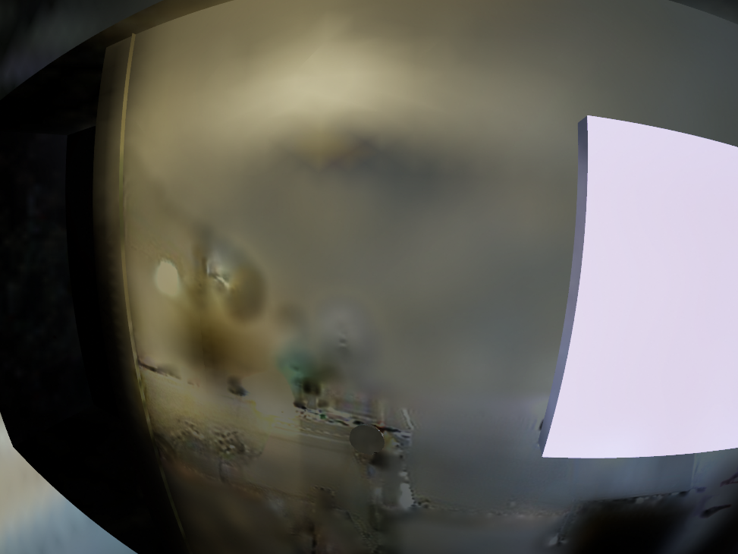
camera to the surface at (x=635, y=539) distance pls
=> 855 mm
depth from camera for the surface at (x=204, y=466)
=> 1210 mm
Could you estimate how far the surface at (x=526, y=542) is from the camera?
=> 950 mm
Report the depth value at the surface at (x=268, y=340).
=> 1028 mm
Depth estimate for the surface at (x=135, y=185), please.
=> 1066 mm
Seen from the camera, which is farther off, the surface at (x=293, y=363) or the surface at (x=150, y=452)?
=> the surface at (x=150, y=452)
